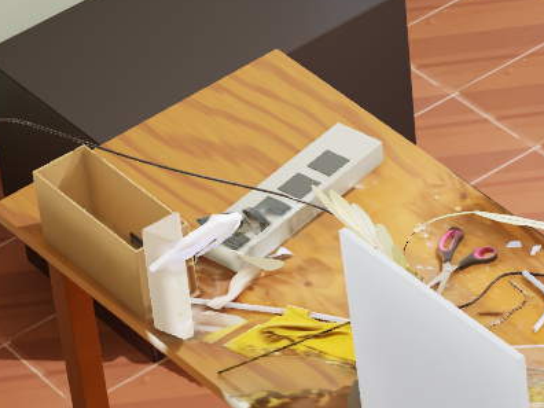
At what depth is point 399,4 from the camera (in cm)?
566.9

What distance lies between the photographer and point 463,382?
12.591 feet

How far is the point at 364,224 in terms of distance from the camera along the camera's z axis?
4.145 metres

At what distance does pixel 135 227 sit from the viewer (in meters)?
4.590

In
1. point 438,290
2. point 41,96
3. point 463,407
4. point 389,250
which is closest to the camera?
point 463,407

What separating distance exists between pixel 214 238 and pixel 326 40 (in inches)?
50.08

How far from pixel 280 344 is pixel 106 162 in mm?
401

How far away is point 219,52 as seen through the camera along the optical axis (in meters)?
5.557

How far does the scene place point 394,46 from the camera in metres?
5.714

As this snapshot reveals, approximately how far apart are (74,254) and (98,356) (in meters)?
0.349

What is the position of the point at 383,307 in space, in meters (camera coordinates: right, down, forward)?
(0.141, 0.130, 3.917)

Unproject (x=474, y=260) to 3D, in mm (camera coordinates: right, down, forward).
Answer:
(295, 82, 4507)

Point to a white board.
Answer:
(434, 371)

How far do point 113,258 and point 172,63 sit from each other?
1119 millimetres

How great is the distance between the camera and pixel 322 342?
4405 millimetres

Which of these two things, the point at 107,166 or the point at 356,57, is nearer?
the point at 107,166

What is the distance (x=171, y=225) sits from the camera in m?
4.356

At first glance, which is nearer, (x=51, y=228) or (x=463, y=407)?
(x=463, y=407)
